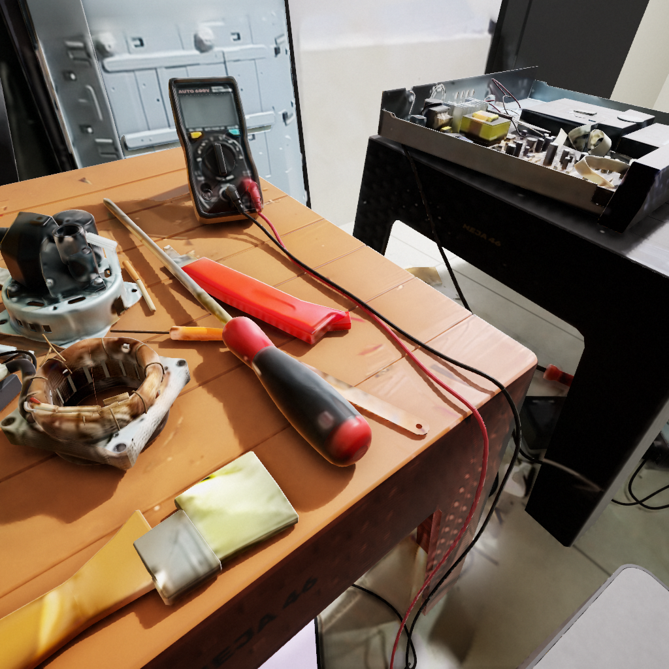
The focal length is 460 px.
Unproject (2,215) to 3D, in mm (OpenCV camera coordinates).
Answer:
(-297, -106, 413)

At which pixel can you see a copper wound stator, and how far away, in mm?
(90, 426), 211 mm

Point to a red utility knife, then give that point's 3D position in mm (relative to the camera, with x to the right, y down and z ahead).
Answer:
(242, 290), at (-66, -32, 332)

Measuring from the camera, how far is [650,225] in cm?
47.9

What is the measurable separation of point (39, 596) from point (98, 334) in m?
0.168

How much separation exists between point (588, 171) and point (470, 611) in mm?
481

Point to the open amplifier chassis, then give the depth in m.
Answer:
(575, 142), 0.583 m

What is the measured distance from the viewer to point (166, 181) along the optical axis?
1.572 feet

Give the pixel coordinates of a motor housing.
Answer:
[70,246]

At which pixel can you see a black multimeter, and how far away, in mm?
(238, 189), 413 mm

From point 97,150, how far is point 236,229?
15.74 inches

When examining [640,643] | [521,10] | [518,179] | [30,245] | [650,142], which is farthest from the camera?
[521,10]

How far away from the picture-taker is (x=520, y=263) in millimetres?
509

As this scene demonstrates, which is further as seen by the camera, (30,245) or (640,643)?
(30,245)

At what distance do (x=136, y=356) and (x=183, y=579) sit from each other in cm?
11.9

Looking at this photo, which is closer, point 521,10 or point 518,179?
point 518,179

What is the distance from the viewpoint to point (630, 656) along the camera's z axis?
199 mm

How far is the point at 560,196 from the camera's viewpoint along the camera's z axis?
47.0 centimetres

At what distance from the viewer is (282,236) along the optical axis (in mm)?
414

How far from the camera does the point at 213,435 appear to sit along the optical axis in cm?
25.0

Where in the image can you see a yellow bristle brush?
[148, 560]

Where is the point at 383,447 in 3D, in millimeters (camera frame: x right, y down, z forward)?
(26, 60, 248)

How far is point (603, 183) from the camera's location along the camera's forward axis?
0.458 metres
